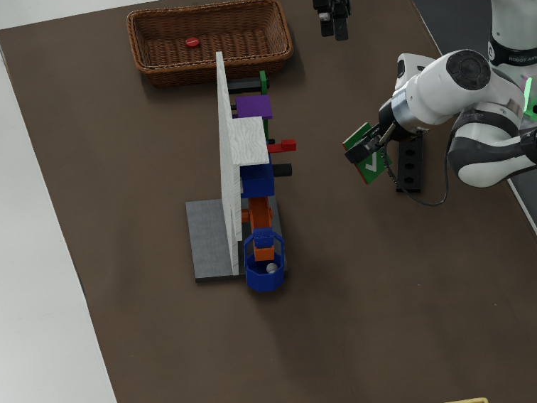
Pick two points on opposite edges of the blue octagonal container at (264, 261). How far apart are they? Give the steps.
Real size ≈ 6.7 cm
Edges: (244, 262), (283, 261)
Size in pixels = √((283 − 244)² + (262 − 261)²) = 39 px
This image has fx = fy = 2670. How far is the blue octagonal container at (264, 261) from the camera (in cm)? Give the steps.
Depth = focal length × real size / size in pixels = 2670 × 6.7 / 39 = 458.7 cm
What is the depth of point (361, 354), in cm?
445.0
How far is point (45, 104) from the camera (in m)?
4.97
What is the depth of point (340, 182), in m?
4.77
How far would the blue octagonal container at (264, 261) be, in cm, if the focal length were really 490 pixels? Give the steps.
Depth = focal length × real size / size in pixels = 490 × 6.7 / 39 = 84.2 cm
